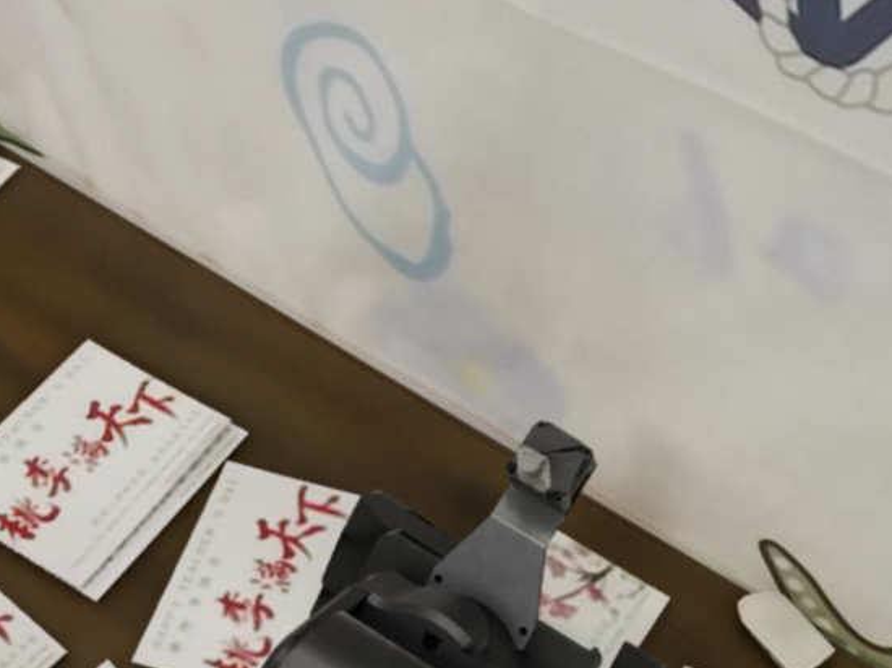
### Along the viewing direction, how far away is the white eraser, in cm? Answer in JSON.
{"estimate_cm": 67.9}

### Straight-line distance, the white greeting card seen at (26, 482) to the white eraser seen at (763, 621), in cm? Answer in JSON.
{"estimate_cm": 35.7}

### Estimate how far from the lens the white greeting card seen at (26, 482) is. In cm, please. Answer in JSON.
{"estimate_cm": 68.8}

